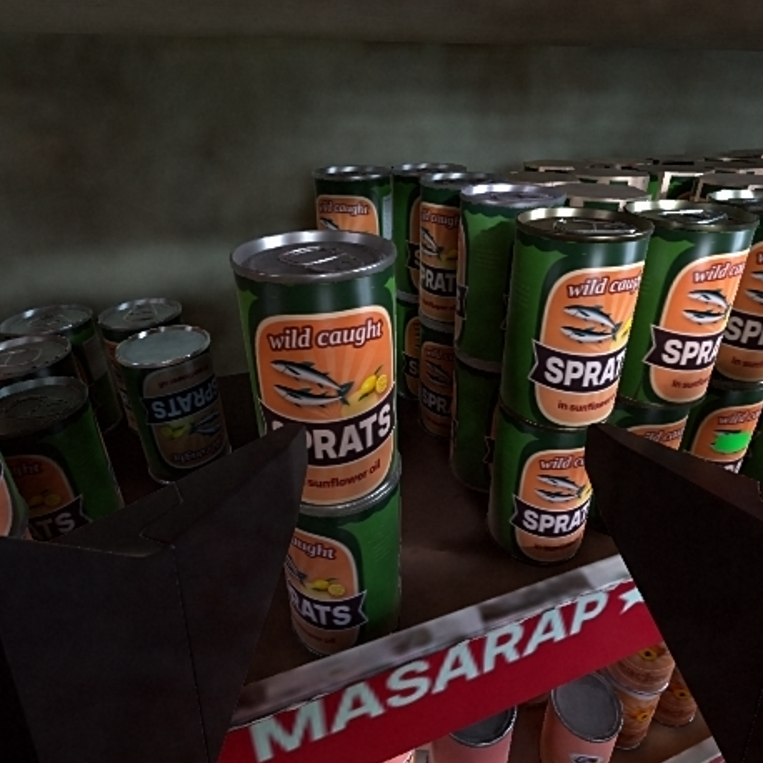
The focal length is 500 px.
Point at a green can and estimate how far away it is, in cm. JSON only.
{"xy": [550, 287], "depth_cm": 19.3}
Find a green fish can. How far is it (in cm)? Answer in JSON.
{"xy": [309, 299], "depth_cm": 14.1}
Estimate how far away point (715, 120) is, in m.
0.509
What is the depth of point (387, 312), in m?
0.159
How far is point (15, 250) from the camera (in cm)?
35.3
